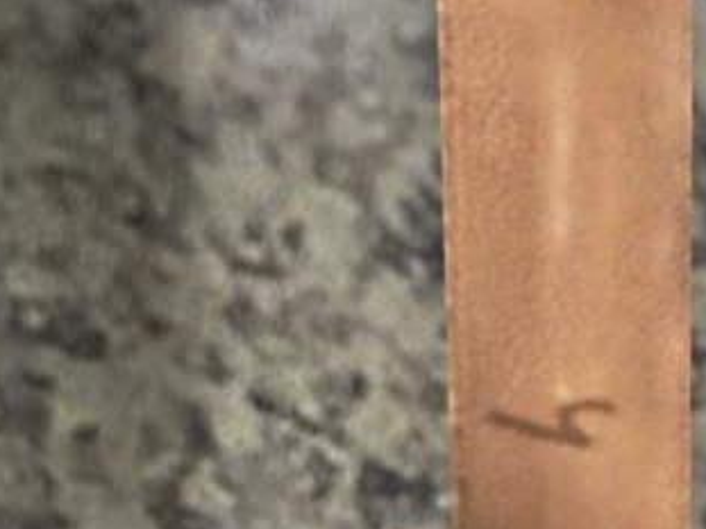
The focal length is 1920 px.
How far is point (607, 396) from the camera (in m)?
0.16
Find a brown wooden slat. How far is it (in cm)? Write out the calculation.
Position in the image: (532, 76)
Edge pixels: (447, 372), (690, 372)
Size in pixels = 690 − 447 = 243 px
True size ≈ 2.1 cm
Distance = focal length × true size ÷ size in pixels = 1920 × 2.1 ÷ 243 = 16.6 cm
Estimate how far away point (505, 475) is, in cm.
16.6
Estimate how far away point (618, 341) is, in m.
0.16
